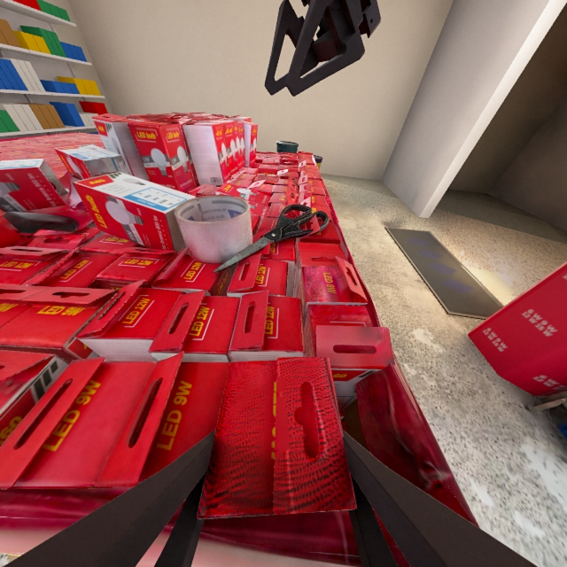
**How far is the grey door mat at (449, 307) to the box at (261, 413)?**
2.000 meters

**How far is the surface at (21, 521) to the surface at (421, 446)?**
0.182 meters

**How far is the surface at (441, 369) to the surface at (87, 354)?**
1.593 meters

**How far is the surface at (179, 362) to the surface at (470, 443)?**
1.441 meters

